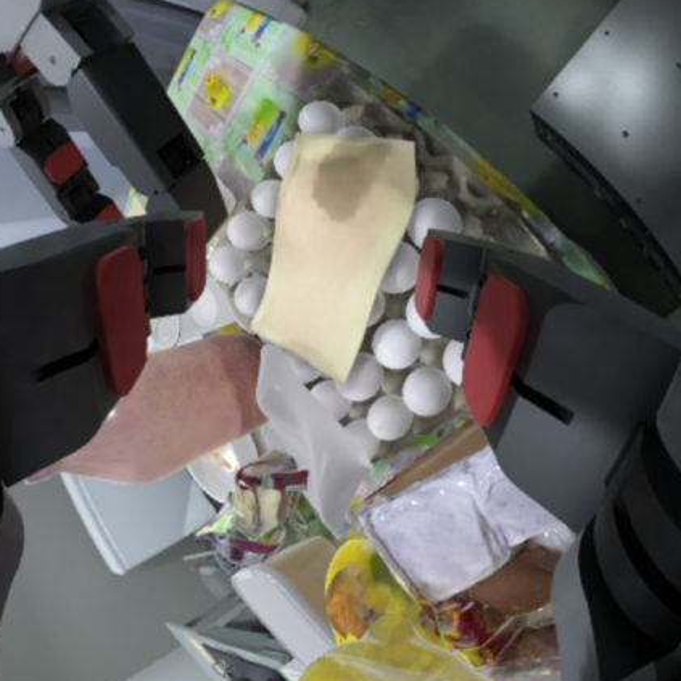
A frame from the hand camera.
the egg at (251, 234) distance from lens: 14 inches.
the pale yellow dough sheet at (343, 200) observed depth: 10 inches.
the spot at pixel (163, 416) distance to camera: 11 inches.
range to the translucent grey wavy sheet at (334, 478): 12 inches.
depth at the spot at pixel (409, 165): 9 inches.
the spot at pixel (110, 400) distance from viewpoint: 3 inches.
distance camera to the spot at pixel (604, 354): 2 inches.
the spot at pixel (483, 593) observed depth: 11 inches.
